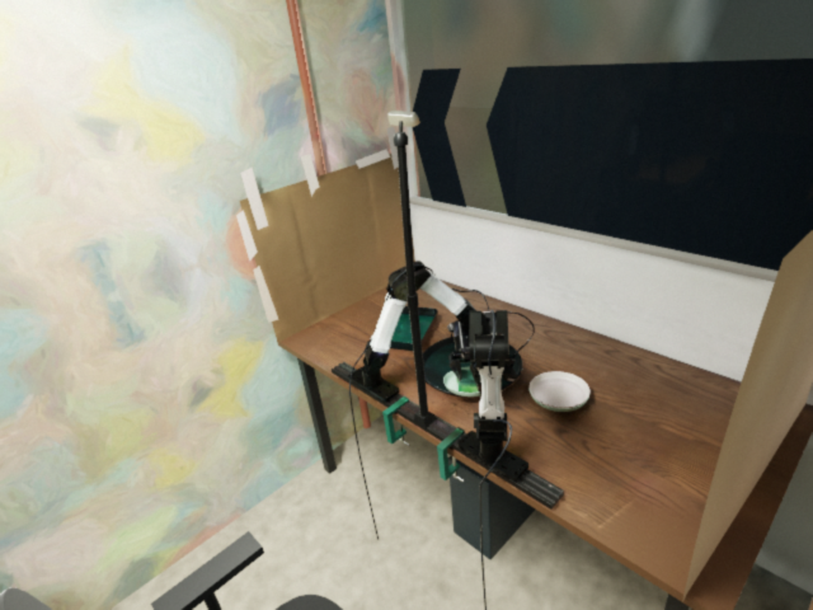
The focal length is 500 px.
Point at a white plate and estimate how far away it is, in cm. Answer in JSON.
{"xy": [546, 390], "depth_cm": 163.3}
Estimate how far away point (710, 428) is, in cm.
143.6
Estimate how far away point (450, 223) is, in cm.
223.5
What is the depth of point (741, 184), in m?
1.410
